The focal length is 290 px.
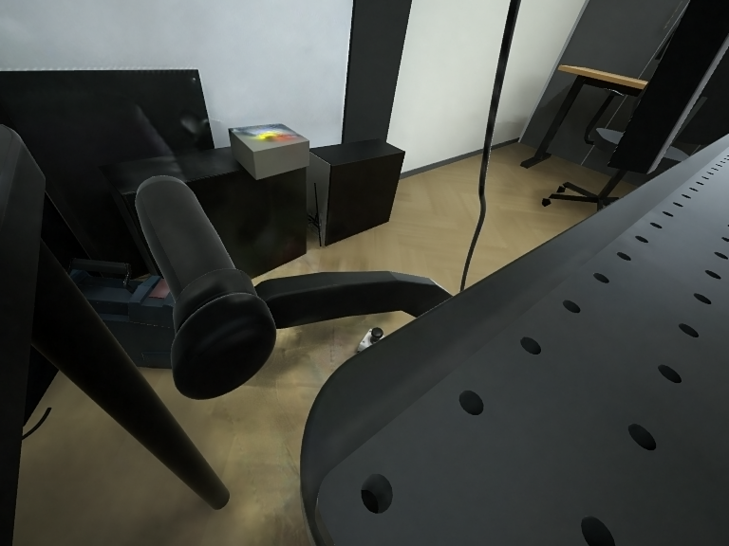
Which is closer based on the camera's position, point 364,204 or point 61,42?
point 61,42

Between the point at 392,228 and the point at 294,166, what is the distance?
732 millimetres

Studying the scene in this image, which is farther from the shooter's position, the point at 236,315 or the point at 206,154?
the point at 206,154

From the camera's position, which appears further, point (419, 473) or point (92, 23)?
point (92, 23)

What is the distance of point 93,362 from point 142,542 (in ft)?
1.962

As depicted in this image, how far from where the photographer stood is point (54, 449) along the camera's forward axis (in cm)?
63.5

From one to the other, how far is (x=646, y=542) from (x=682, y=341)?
74mm

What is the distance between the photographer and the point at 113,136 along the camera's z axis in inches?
29.88

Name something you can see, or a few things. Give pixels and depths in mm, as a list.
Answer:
- black handle [216,333]: 65 mm

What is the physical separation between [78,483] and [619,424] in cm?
93.6

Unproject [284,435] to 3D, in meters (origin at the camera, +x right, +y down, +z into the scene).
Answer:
(-0.201, 0.408, 0.722)

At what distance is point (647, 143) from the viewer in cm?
23.5

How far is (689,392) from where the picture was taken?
82mm

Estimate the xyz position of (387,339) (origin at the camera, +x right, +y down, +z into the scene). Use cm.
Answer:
(0.8, 2.3, 9.7)

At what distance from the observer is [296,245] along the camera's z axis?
3.840ft

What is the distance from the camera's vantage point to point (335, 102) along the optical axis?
1273 millimetres

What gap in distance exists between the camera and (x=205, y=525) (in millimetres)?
582

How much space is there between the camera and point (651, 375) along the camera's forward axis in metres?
0.084
